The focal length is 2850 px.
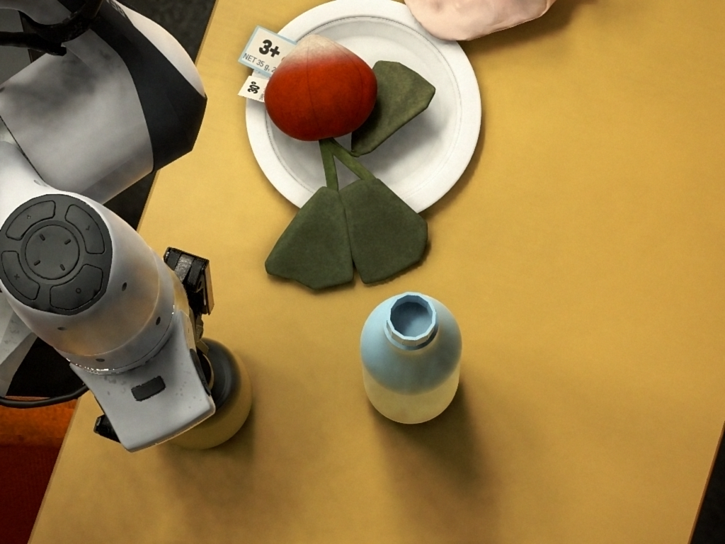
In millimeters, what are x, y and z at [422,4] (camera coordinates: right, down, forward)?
(44, -199, 2115)

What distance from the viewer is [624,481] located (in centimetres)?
207.3

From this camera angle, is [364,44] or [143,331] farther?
[364,44]

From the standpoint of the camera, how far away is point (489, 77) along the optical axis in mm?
2129

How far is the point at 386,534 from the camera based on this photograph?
2065 millimetres

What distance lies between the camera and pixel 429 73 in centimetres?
212.6

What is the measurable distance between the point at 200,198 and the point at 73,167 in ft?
1.292

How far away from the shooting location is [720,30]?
213.6 cm

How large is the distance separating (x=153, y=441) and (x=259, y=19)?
0.458 m

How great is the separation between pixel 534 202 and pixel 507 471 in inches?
7.94

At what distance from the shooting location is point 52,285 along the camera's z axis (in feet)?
5.449

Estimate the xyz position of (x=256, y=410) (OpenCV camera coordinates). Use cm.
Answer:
(-7.7, 10.1, 208.1)

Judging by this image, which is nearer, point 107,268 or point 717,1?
point 107,268

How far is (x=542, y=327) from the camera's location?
82.43 inches

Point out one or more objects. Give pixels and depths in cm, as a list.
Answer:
- light blue bottle [413,392]: 192.5 cm

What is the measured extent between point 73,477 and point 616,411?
39.9cm

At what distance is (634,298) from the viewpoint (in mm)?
2098
